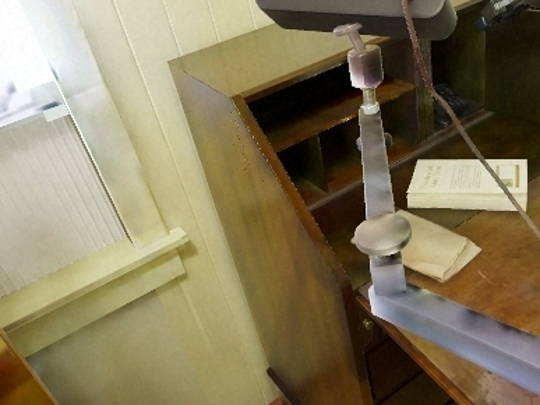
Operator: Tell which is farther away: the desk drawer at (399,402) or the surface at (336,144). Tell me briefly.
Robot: The surface at (336,144), I'd say.
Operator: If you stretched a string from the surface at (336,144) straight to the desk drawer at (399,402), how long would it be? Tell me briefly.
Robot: Estimated: 54.0 cm.
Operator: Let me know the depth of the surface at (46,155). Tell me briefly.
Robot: 109.9 cm.
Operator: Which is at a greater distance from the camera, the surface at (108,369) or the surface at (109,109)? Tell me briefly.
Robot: The surface at (108,369), it's more distant.
